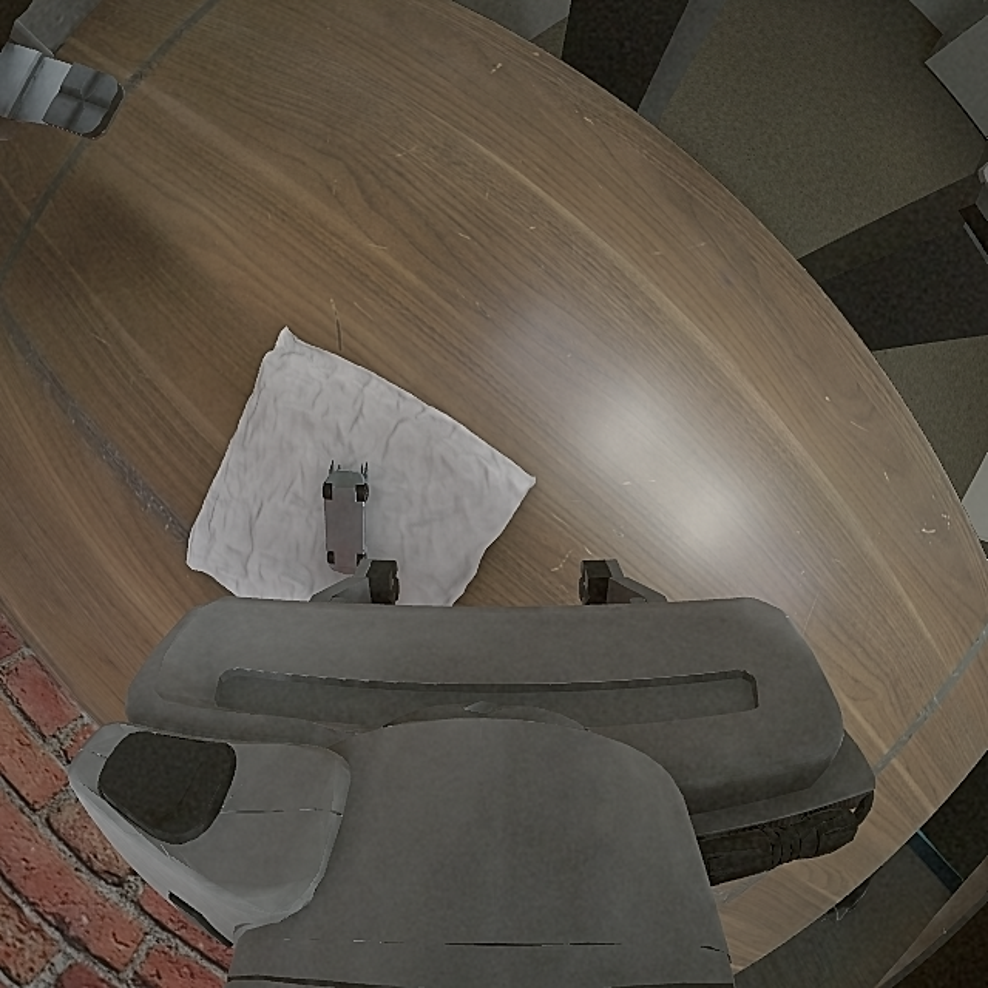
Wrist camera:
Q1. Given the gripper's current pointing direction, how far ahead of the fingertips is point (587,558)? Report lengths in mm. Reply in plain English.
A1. 121 millimetres more.

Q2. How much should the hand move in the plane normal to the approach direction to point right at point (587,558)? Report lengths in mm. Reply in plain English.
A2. To center point (587,558) on the tool axis, the gripper moves 66 millimetres to the right and 58 millimetres down.

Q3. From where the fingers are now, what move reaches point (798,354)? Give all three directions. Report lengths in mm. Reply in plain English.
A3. Shift 230 millimetres to the right, 88 millimetres up and 154 millimetres forward.

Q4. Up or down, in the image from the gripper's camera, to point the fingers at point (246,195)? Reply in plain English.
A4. Nudge it up.

